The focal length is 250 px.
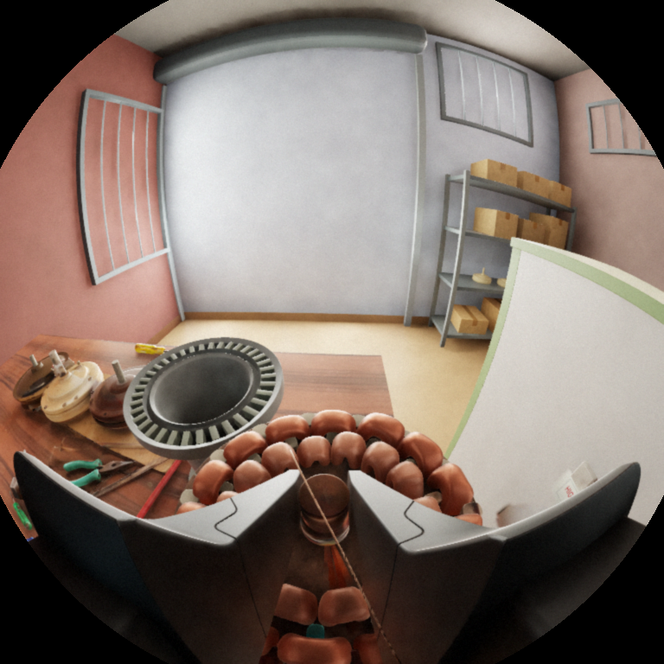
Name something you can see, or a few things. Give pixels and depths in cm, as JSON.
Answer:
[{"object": "hacksaw blade", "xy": [147, 467], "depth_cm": 27.2}, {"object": "cream fan motor housing", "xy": [73, 398], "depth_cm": 30.3}, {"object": "green handled pliers", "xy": [86, 480], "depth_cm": 21.0}]

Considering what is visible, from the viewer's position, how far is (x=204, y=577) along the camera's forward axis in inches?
0.73

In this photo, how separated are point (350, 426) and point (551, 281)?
547 millimetres

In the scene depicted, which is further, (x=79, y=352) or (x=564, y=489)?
(x=79, y=352)

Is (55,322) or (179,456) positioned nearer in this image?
(179,456)

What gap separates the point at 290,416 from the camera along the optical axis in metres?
0.12

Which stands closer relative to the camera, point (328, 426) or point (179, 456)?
point (328, 426)

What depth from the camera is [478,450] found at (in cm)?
65.0

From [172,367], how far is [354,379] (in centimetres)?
33.7

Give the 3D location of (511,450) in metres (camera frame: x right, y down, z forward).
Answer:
(0.459, 0.302, 0.490)

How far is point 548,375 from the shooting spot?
397 mm

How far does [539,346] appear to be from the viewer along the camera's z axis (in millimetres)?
432

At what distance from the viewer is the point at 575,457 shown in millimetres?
278

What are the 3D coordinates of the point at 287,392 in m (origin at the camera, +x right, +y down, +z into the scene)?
(-0.081, 0.111, 0.449)

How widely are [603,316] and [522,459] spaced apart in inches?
15.01

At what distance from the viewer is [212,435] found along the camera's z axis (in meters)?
0.16

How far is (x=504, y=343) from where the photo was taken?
57.4 cm

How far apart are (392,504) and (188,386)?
0.26 meters
